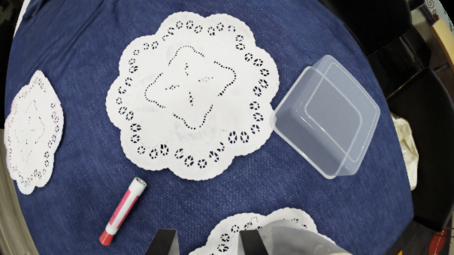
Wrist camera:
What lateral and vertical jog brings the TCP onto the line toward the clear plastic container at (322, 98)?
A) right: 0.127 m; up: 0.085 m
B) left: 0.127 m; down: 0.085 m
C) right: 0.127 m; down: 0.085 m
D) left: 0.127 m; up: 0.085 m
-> A)
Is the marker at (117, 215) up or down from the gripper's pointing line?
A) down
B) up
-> A)
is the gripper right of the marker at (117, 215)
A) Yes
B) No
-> A)
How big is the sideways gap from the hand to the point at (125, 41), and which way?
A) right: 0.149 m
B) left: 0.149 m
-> B)
